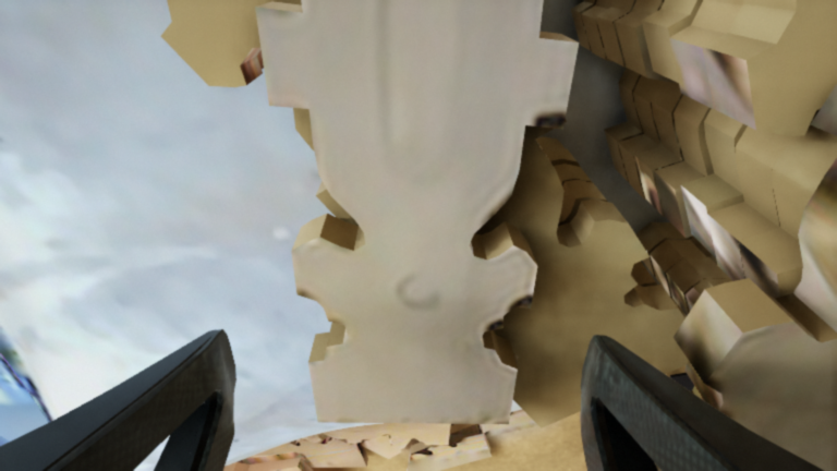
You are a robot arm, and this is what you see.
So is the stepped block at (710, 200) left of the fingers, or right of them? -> Right
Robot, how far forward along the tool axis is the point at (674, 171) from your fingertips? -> Approximately 59 millimetres
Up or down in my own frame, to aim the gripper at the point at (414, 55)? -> Up
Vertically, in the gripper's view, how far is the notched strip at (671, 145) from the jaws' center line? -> 23 millimetres up
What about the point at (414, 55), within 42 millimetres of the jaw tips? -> No
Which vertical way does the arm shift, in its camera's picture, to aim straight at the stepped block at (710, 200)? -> Up
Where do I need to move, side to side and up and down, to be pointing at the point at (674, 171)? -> 80 millimetres to the right, then 18 millimetres up
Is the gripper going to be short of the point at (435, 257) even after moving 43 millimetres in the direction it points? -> No
